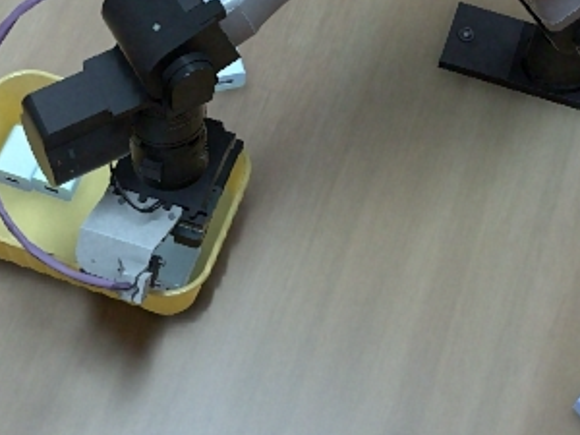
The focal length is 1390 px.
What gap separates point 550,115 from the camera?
4.187ft

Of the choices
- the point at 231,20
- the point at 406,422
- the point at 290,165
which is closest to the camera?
the point at 231,20

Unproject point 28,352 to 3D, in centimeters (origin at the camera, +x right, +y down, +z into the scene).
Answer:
(-21.3, 11.0, 112.6)

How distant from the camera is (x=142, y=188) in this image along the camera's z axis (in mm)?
1035

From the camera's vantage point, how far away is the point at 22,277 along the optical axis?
3.800ft

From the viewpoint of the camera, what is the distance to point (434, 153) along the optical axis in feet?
4.091

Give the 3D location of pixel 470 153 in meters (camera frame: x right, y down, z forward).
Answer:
(0.162, -0.057, 1.250)

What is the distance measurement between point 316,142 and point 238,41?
0.337m

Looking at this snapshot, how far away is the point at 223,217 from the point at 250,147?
0.255 feet

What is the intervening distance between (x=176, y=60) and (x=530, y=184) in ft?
1.505

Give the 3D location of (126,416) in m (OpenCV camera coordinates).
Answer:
(-0.130, 0.159, 1.105)

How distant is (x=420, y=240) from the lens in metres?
1.203

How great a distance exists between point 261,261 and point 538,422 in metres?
0.263

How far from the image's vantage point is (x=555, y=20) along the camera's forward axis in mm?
1140

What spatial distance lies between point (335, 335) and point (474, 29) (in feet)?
1.117

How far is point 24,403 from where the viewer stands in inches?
43.48

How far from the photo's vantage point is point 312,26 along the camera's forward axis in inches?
51.46

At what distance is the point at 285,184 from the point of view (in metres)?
1.220

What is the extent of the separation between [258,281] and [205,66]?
321 mm

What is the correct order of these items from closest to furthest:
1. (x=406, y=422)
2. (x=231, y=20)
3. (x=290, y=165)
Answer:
(x=231, y=20)
(x=406, y=422)
(x=290, y=165)

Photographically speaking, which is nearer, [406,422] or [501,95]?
[406,422]

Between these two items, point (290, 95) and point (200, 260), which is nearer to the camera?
point (200, 260)
